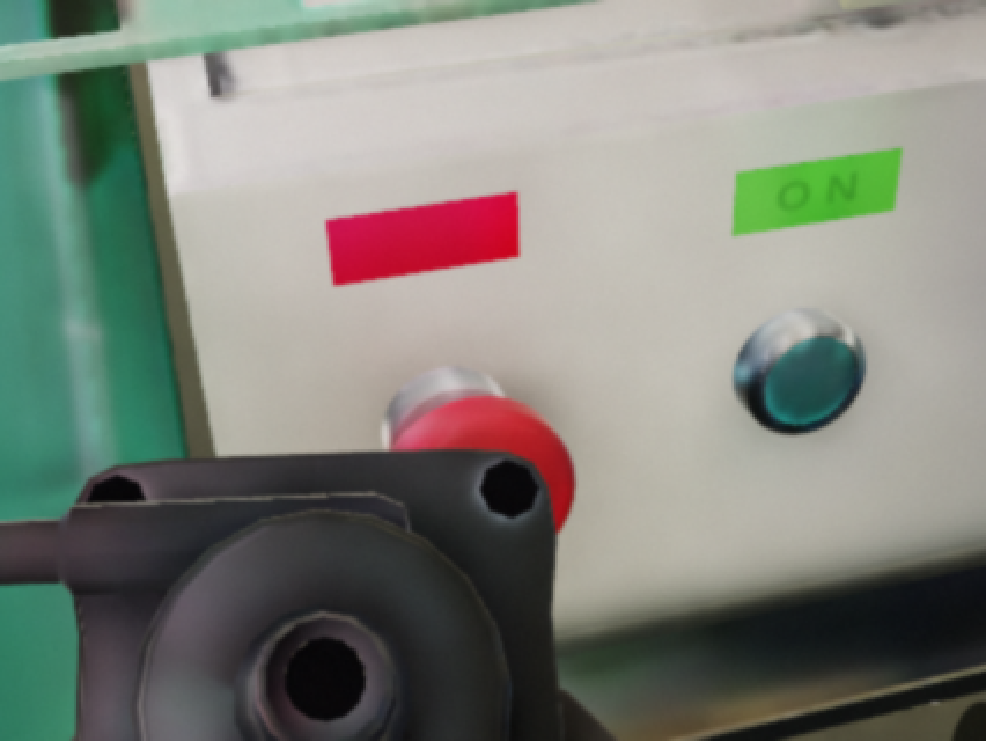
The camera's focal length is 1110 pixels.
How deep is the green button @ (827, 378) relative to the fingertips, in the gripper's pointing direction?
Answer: 5.2 inches
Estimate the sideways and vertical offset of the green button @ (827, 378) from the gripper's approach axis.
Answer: right 4.4 inches and down 0.9 inches
